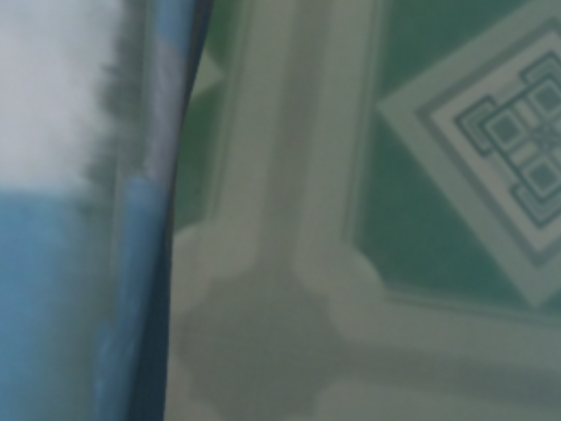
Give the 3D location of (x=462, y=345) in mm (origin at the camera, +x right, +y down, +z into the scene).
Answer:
(152, 112, 775)

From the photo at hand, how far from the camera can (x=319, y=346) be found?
76.3 cm

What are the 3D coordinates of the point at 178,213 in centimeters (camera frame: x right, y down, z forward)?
(-8.3, 0.3, 78.1)

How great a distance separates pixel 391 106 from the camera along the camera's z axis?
0.83 meters

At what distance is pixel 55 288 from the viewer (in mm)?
195

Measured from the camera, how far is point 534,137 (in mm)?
833

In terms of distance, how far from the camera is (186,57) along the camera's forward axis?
0.23 meters

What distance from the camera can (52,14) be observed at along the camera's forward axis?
8.28 inches

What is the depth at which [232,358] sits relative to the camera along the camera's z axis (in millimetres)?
754

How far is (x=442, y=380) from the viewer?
766 mm

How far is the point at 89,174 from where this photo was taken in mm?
203

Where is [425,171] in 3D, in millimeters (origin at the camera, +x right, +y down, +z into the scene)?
(126, -34, 814)
